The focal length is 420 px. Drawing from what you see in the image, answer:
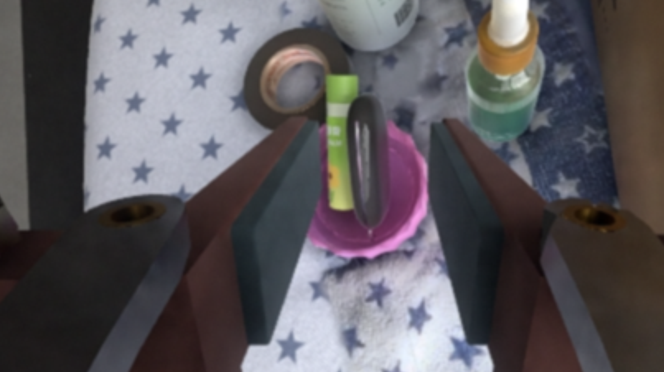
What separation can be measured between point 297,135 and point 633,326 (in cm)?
7.7

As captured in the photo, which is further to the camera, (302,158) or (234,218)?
(302,158)

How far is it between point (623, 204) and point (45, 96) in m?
0.475

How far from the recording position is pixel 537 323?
0.040 meters

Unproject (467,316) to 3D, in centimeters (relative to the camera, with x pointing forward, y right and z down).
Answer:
(5.8, 2.0, 1.9)

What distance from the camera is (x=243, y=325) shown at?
5.9 cm

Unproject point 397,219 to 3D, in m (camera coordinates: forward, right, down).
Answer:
(0.204, 0.034, 0.017)

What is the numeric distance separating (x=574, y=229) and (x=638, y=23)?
0.147 meters

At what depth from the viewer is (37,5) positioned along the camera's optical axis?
0.456m

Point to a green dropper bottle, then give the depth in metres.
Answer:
(508, 114), 0.162 metres

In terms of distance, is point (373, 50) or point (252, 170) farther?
point (373, 50)

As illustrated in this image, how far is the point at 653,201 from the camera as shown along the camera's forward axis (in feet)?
0.441

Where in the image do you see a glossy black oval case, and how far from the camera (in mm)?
(366, 142), 174 mm

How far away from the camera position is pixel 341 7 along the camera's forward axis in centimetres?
19.7

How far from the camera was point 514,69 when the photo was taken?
14.0 cm

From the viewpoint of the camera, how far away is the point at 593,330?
2.5 cm

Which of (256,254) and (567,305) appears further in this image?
(256,254)

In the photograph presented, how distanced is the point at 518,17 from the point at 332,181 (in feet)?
0.360

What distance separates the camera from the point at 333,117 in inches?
7.58
